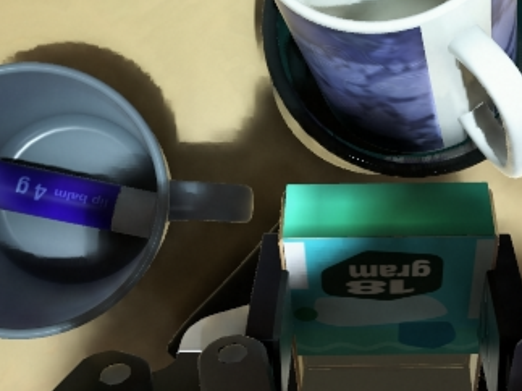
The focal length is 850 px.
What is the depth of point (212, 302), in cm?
33.8
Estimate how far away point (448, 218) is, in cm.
16.9
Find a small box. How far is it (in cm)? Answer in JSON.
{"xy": [411, 335], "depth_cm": 18.9}
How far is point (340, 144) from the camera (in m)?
0.283
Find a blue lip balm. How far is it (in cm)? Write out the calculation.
Position in the image: (62, 196)
Edges: (63, 220), (72, 176)
Size in the image = √((72 − 63)² + (220 − 176)²) = 45 px
True size ≈ 1.8 cm
Depth = focal length × true size / size in the image = 850 × 1.8 / 45 = 34.0 cm
